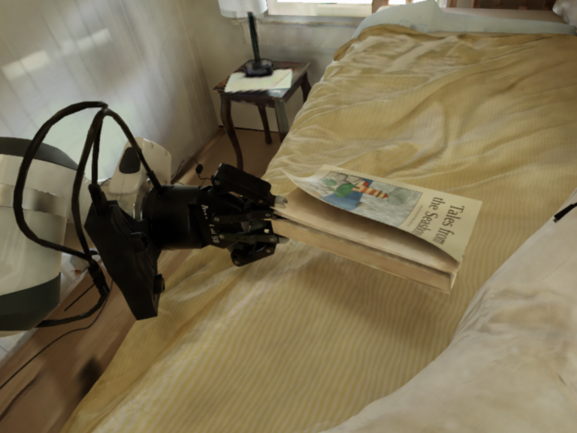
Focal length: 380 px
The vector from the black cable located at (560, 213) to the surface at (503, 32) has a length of 114.5 cm.
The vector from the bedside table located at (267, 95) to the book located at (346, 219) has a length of 144.9 cm.
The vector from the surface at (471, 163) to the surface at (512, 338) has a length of 55.6 cm.
